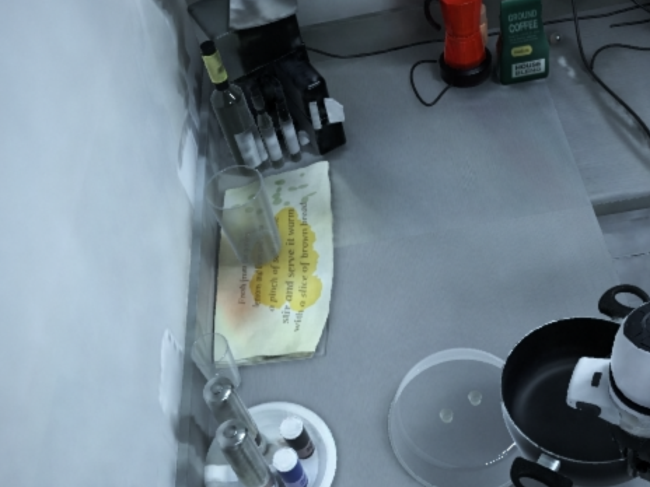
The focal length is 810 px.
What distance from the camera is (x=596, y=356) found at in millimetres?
1298

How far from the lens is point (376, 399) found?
1427 mm

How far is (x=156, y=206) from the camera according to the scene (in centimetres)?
143.7

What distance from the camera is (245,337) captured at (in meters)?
1.550

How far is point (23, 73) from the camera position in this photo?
992 millimetres

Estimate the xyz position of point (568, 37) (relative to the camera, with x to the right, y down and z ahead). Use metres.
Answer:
(0.584, -0.497, 1.951)

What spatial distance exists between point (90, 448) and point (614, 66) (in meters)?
1.437

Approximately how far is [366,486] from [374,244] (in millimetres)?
513

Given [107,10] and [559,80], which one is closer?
[107,10]

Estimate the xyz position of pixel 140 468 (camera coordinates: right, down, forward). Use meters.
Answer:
(-0.263, 0.322, 1.161)

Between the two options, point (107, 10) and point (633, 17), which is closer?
point (107, 10)

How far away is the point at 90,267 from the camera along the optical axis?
1099 millimetres

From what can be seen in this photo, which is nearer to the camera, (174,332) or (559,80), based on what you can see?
(174,332)

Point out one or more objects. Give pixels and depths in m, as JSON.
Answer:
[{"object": "tall translucent container", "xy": [247, 207], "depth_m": 1.509}]

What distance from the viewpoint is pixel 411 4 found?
1.979 meters

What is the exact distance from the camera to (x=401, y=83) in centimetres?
195.8

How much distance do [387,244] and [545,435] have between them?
0.544 meters

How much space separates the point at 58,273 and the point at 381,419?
64.5 centimetres
